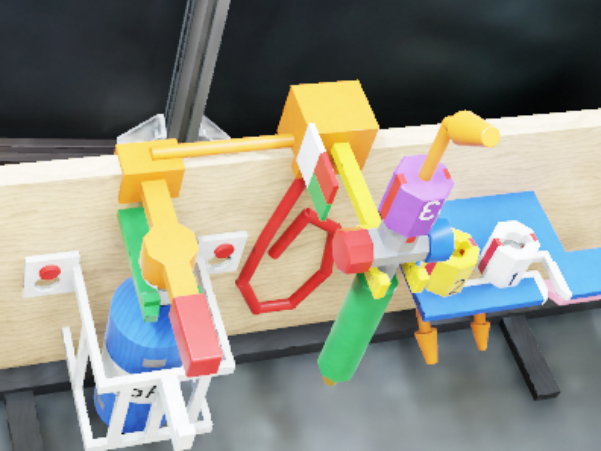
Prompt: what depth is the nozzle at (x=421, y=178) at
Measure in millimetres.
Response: 505 millimeters.

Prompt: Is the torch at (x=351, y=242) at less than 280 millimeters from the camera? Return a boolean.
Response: False

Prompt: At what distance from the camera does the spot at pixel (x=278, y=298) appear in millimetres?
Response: 707 millimeters.

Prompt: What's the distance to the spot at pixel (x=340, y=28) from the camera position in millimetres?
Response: 741 millimeters.

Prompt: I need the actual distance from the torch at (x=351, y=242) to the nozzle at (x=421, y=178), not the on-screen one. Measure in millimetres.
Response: 45 millimeters.

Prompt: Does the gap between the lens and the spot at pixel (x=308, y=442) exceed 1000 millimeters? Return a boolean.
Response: False

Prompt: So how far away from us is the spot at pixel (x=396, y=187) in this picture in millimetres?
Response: 506 millimeters.

